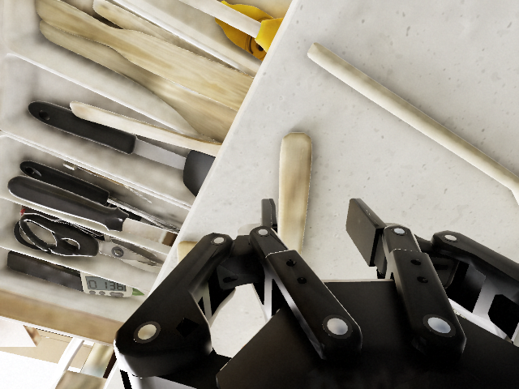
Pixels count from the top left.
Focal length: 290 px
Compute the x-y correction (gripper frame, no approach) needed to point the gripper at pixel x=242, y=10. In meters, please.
Left: 0.044 m / up: 0.139 m.
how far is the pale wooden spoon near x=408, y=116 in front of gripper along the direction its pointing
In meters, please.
0.045 m.
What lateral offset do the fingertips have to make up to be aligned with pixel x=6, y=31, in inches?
Left: 10.6 in.
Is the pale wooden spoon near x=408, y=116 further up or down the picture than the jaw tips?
Up.
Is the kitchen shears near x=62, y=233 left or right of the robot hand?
Left.
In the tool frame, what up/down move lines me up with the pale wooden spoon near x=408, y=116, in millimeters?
Up: 50 mm.
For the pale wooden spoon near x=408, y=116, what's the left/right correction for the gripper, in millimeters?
Right: 73 mm.
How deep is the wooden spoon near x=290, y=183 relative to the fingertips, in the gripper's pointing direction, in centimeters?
5.6 cm.
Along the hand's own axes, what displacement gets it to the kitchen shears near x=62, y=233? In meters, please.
Left: 0.308 m / down: 0.132 m / forward: 0.209 m.
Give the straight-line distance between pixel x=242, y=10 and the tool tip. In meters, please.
0.239 m.
